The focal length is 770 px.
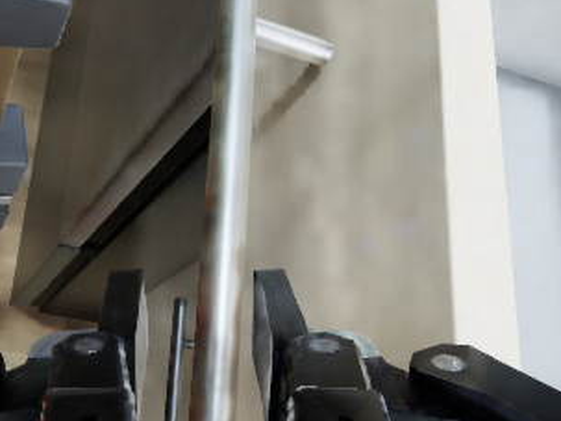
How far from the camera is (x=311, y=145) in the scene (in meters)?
0.248

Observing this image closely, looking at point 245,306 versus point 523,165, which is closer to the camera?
point 245,306

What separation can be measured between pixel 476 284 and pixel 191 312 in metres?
0.554

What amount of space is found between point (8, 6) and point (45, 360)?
71 millimetres

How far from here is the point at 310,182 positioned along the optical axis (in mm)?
244

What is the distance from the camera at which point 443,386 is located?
118 millimetres

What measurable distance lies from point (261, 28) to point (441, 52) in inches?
2.44

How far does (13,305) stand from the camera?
2.983ft

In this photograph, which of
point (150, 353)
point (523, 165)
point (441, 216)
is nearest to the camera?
point (441, 216)

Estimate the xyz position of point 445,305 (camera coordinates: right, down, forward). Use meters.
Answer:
(0.036, 0.021, 0.176)

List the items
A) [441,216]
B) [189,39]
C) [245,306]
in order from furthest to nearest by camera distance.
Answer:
[189,39] → [245,306] → [441,216]

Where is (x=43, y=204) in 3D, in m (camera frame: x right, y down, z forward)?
(-0.267, -0.006, 0.841)

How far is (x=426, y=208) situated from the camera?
0.190 meters

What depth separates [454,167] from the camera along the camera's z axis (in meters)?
0.188

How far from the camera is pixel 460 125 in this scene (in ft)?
0.635

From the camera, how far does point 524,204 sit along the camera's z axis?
1.101ft

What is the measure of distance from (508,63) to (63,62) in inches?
27.26

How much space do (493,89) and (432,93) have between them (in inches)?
0.67

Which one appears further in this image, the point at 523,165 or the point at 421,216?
the point at 523,165

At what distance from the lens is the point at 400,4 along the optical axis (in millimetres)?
220

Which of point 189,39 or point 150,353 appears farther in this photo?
point 150,353

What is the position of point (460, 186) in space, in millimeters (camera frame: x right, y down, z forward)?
(41, -6, 187)
